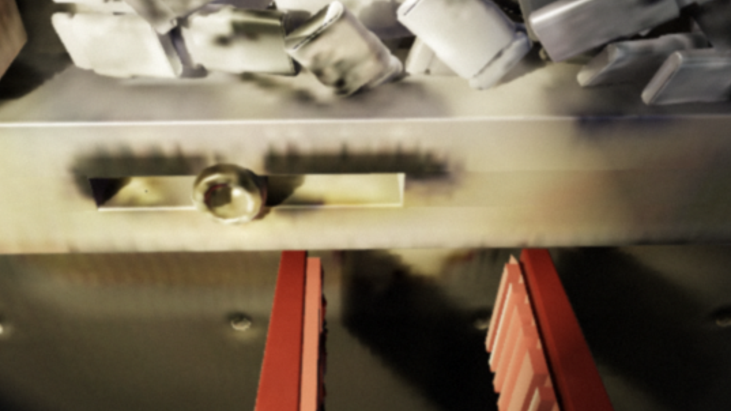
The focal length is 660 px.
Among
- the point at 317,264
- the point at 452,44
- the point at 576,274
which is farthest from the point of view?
the point at 576,274

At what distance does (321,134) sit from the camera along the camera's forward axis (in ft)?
0.264

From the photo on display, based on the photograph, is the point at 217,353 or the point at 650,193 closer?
the point at 650,193

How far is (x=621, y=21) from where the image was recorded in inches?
2.75

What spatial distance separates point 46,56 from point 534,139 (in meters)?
0.066

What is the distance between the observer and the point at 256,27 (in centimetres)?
7.6

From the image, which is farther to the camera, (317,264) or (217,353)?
(217,353)

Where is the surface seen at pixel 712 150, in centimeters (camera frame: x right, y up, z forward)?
(4.4, 0.7, 8.5)

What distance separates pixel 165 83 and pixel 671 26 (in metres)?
0.069

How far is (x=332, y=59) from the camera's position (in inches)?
2.99

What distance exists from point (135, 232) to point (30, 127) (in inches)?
0.78

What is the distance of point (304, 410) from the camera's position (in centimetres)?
8.1

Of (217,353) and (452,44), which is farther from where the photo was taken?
(217,353)

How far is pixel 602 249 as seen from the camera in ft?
0.401

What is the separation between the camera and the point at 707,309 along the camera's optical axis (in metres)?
0.135

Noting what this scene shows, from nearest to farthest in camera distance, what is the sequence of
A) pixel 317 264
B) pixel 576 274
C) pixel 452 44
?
pixel 452 44, pixel 317 264, pixel 576 274

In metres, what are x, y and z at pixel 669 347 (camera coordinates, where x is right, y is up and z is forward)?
(0.065, -0.031, 0.143)

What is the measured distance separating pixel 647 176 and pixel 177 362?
101 millimetres

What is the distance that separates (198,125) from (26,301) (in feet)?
0.233

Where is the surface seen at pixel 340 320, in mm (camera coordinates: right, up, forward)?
(-5, -23, 133)

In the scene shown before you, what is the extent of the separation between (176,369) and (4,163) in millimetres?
73

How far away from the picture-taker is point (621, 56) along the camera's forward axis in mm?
79

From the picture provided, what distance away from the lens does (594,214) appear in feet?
0.301
